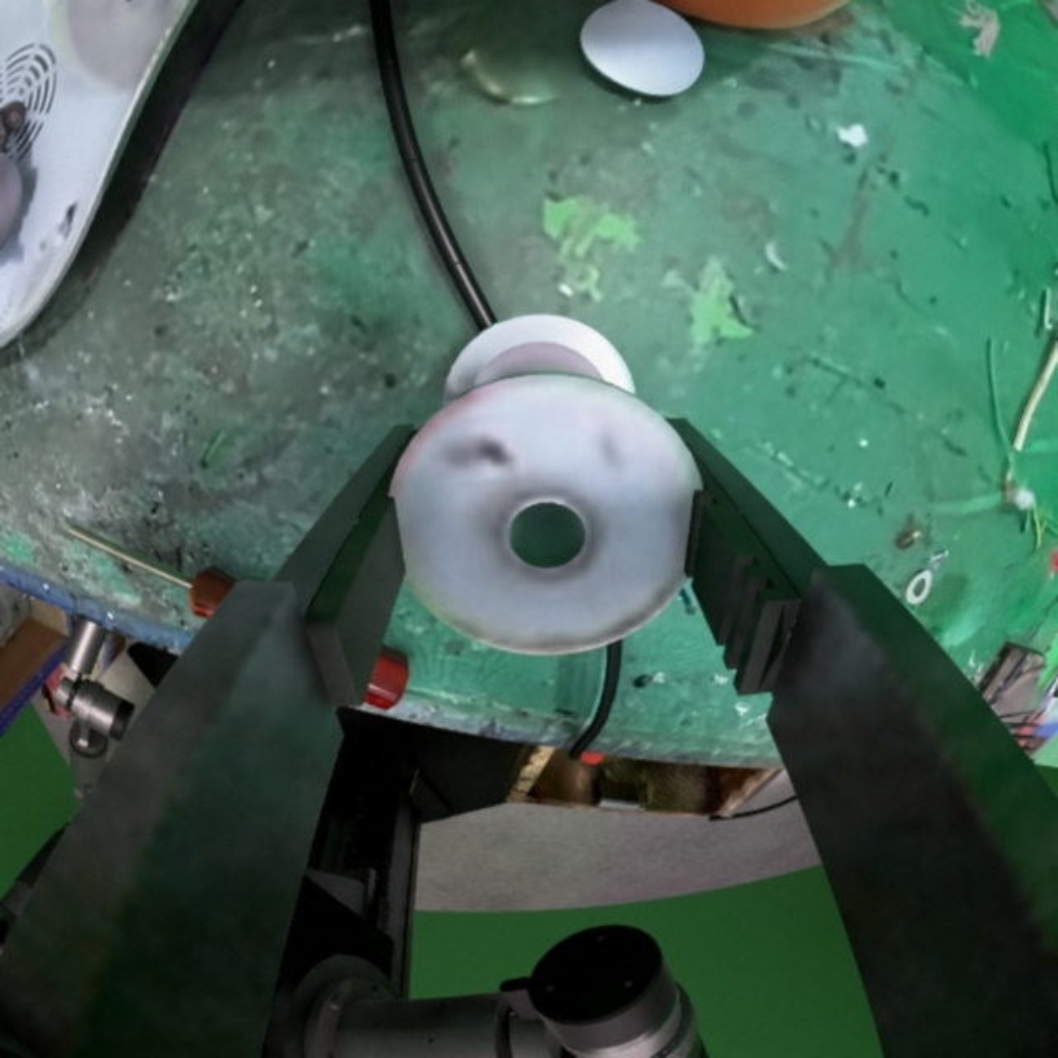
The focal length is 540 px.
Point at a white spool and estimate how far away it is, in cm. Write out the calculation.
Position in the image: (587, 505)
Edges: (411, 590), (656, 410)
Apparent span = sqrt((656 - 411)^2 + (590 - 410)^2) = 304 px
True span ≈ 4.0 cm
Depth = focal length * true span / apparent span = 540 * 4.0 / 304 = 7.1 cm
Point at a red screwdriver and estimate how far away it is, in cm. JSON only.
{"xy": [205, 582], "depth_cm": 17.8}
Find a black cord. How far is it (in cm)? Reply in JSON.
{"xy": [420, 174], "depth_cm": 13.8}
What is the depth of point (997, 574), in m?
0.227
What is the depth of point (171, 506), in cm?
18.0
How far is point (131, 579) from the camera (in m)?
0.192
